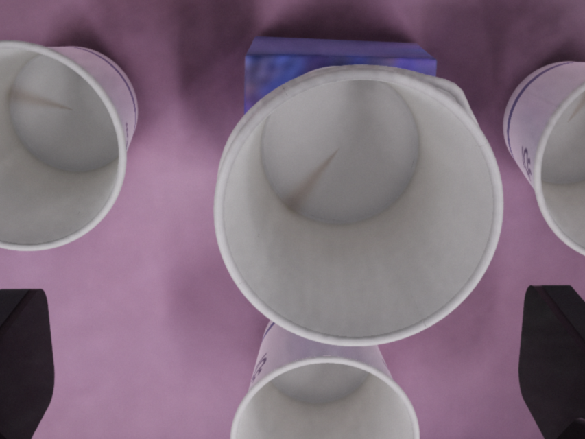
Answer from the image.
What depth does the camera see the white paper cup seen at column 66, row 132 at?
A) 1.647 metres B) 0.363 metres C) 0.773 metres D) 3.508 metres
B) 0.363 metres
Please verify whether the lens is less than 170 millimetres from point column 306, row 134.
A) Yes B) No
B) No
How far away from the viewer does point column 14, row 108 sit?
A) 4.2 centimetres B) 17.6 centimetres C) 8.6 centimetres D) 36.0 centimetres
D) 36.0 centimetres
